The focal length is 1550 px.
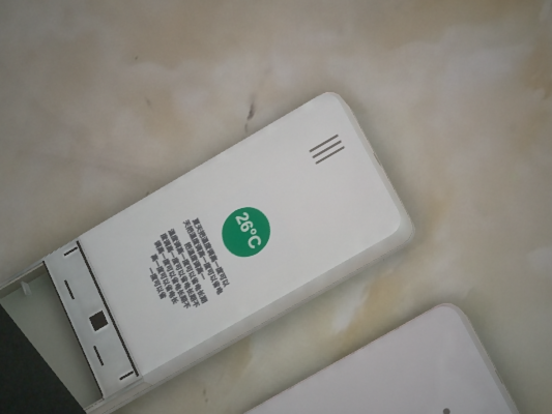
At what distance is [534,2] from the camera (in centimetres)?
48.4

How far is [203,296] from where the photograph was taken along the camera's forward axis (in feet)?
1.556

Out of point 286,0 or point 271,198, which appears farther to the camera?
point 286,0

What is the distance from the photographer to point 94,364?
481 mm

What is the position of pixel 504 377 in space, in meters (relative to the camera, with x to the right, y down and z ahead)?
(0.068, 0.050, 0.459)

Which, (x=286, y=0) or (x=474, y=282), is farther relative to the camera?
(x=286, y=0)

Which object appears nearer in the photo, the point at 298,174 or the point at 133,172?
the point at 298,174

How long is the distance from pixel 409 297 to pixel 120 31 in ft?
0.452

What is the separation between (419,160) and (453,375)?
0.073 metres

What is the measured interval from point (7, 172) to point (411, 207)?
0.462ft

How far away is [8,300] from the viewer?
50.6 centimetres

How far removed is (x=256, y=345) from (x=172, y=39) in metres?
0.109

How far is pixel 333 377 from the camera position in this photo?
17.96 inches

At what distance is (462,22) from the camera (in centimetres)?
48.9

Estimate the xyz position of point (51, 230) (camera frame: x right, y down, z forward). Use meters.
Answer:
(-0.075, 0.008, 0.515)

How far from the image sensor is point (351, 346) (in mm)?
475

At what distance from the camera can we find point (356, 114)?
49.2 cm
